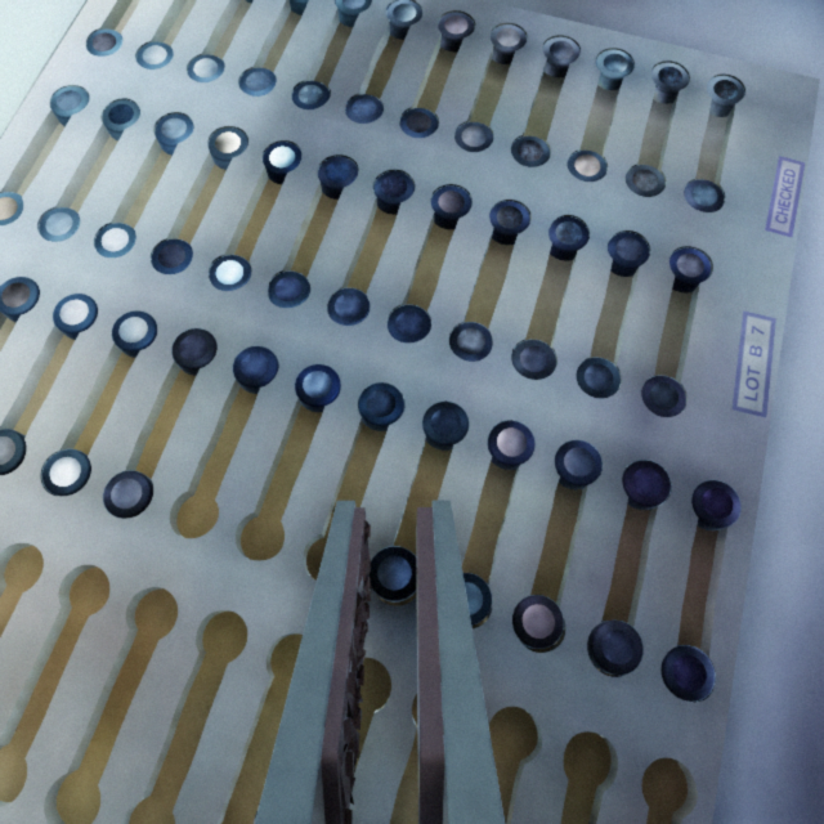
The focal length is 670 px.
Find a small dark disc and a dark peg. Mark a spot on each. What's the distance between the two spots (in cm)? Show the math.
Small dark disc: at (677, 676), depth: about 13.7 cm
Dark peg: at (506, 437), depth: about 15.3 cm
Difference in the image plane: about 5.8 cm
Depth difference = 15.3 - 13.7 = 1.6 cm
Straight-line distance = sqrt(difference in the image plane^2 + depth difference^2) = sqrt(5.8^2 + 1.6^2) = 6.0 cm
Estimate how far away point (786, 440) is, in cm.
16.1
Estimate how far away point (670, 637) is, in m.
0.140
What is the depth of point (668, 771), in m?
0.136
